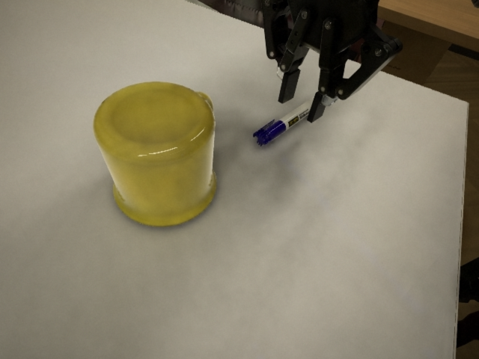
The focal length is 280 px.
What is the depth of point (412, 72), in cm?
137.7
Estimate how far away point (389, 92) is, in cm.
42.0
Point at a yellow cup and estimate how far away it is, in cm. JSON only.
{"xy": [144, 143], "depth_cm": 18.7}
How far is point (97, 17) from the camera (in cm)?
47.0
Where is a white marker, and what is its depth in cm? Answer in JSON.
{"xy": [293, 116], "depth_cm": 33.8}
